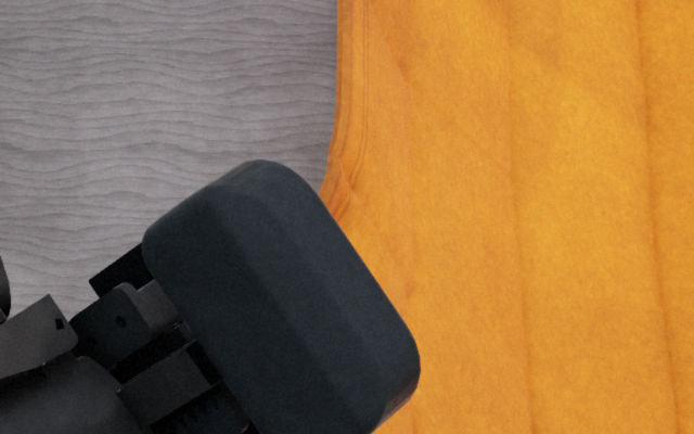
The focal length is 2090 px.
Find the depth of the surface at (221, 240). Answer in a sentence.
It's roughly 427 mm from the lens.
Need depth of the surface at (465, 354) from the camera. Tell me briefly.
About 647 mm from the camera.
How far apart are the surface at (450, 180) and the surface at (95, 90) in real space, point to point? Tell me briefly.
Around 187 mm, point to point.
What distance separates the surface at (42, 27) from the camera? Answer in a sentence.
I'd estimate 821 mm.
